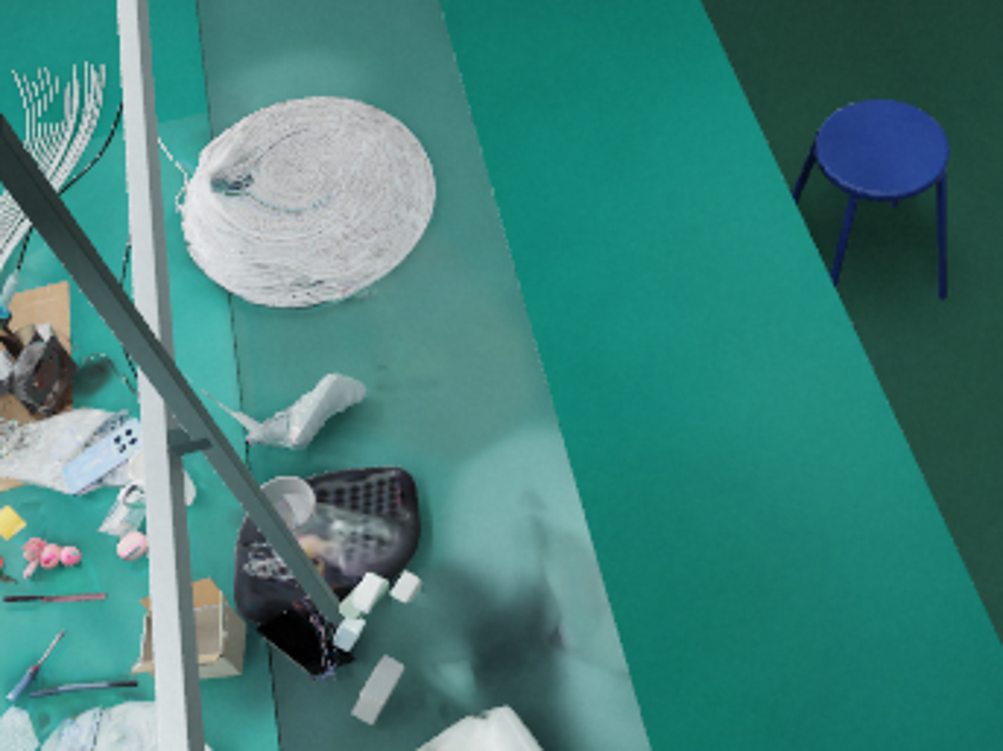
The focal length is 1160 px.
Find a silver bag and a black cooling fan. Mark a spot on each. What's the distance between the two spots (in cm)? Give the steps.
Silver bag: pixel (331, 398), depth ≈ 207.7 cm
Black cooling fan: pixel (51, 360), depth ≈ 215.8 cm
Offset in the image plane ≈ 54.6 cm
Depth offset = 215.8 − 207.7 = 8.1 cm
Total distance = √(offset in the image plane² + depth offset²) = √(54.6² + 8.1²) = 55.2 cm
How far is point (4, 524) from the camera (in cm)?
207.2
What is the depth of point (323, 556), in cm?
195.5
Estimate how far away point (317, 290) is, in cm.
228.1
